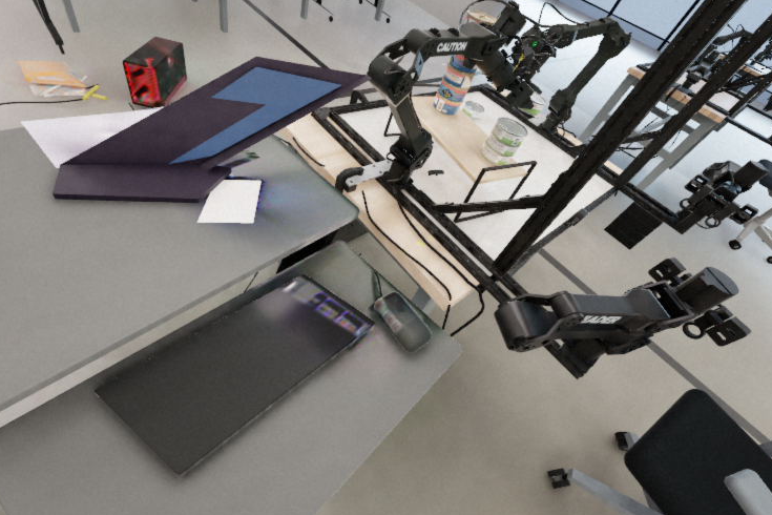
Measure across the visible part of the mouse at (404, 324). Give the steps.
Actual span ≈ 11.3 cm
Endpoints: (382, 296), (422, 346)
Span in the image = √((422 − 382)² + (346 − 296)²) = 64 px
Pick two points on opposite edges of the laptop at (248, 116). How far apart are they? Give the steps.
Actual span ≈ 44.0 cm
Endpoints: (98, 200), (335, 69)
Span in the image = √((335 − 98)² + (200 − 69)²) = 271 px
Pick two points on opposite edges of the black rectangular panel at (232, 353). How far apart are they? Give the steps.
Actual span ≈ 15.7 cm
Endpoints: (210, 325), (272, 405)
Span in the image = √((272 − 210)² + (405 − 325)²) = 101 px
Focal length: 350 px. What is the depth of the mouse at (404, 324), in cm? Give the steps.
Distance = focal length × actual span / span in the image = 350 × 11.3 / 64 = 61.8 cm
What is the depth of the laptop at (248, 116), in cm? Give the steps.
Distance = focal length × actual span / span in the image = 350 × 44.0 / 271 = 56.8 cm
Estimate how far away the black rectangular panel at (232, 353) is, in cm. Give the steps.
Distance = focal length × actual span / span in the image = 350 × 15.7 / 101 = 54.4 cm
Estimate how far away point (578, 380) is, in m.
1.710
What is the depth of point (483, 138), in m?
1.042
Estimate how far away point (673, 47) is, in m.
0.510
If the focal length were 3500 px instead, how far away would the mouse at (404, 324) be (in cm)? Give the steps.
Distance = focal length × actual span / span in the image = 3500 × 11.3 / 64 = 618.0 cm
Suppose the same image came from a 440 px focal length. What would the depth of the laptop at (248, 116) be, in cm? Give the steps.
Distance = focal length × actual span / span in the image = 440 × 44.0 / 271 = 71.4 cm
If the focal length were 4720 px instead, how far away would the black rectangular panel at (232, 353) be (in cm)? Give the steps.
Distance = focal length × actual span / span in the image = 4720 × 15.7 / 101 = 733.7 cm
